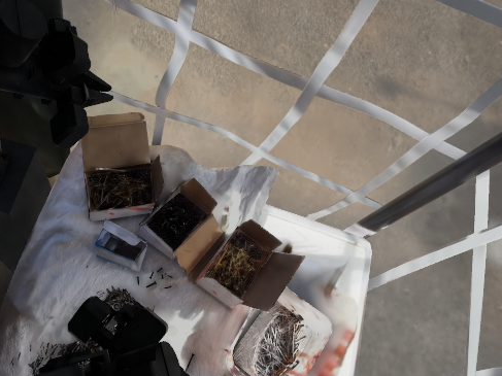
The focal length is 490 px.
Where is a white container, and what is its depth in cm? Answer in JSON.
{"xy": [312, 344], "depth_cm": 89.7}
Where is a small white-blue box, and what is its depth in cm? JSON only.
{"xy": [121, 250], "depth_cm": 89.2}
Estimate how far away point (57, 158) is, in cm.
141.1
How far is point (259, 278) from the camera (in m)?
0.870
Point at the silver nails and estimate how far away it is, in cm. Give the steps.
Pixel: (277, 329)
Edge pixels: (250, 375), (294, 314)
Apparent span = sqrt((294 - 250)^2 + (375 - 314)^2) = 75 px
Real span ≈ 13.8 cm
Distance from the camera = focal length * real span / apparent span = 490 * 13.8 / 75 = 90.2 cm
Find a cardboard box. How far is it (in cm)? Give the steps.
Pixel: (105, 136)
Edge pixels: (116, 114), (128, 216)
Apparent span = sqrt((128 - 116)^2 + (216 - 114)^2) = 103 px
Real span ≈ 18.5 cm
Distance from the camera = focal length * real span / apparent span = 490 * 18.5 / 103 = 88.0 cm
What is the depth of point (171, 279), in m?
0.900
